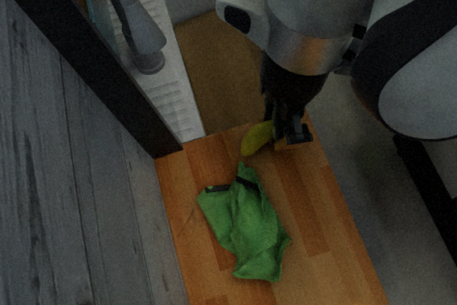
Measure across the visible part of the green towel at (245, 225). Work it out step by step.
Actual size: about 15.7 cm
Opposite edges: (223, 184), (275, 282)
Apparent size = sqrt((275 - 223)^2 + (282 - 184)^2) = 111 px
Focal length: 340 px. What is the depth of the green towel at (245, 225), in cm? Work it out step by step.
Distance = focal length * actual size / apparent size = 340 * 15.7 / 111 = 48.1 cm
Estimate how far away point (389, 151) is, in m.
1.116
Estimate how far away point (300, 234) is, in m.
0.467
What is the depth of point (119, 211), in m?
0.324
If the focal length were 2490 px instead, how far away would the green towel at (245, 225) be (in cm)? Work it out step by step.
Distance = focal length * actual size / apparent size = 2490 * 15.7 / 111 = 352.2 cm
